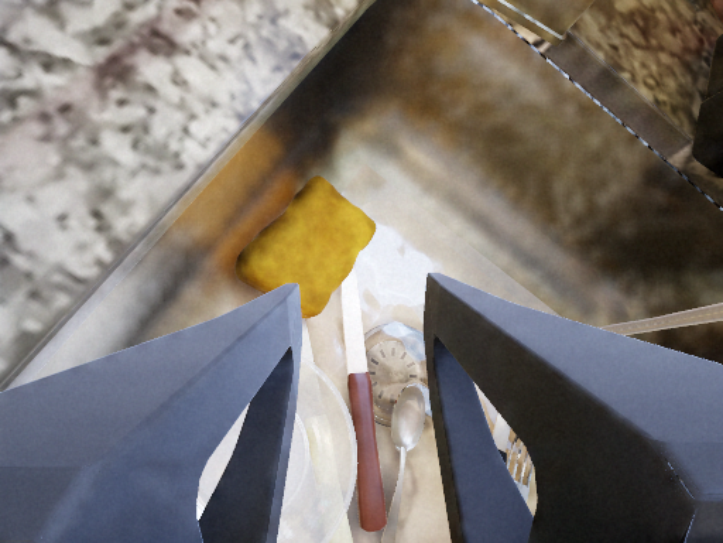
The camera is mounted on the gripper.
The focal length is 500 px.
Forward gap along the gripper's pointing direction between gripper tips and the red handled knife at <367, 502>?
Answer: Around 10.9cm
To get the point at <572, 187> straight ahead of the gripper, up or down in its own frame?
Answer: Down
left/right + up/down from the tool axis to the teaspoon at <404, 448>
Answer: 2.8cm to the right, then 20.1cm down
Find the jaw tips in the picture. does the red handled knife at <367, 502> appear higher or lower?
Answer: Lower
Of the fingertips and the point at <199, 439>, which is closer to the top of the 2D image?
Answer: The fingertips
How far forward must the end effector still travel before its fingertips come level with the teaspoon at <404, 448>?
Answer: Around 14.1cm
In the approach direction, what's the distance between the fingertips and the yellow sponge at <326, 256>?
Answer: Around 19.1cm
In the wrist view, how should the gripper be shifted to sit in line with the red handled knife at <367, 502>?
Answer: 0.4cm to the right, then 21.2cm down
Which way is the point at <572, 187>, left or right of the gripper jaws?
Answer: Right
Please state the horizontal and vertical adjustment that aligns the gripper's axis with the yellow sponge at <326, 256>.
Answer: 2.2cm to the left, then 8.6cm down
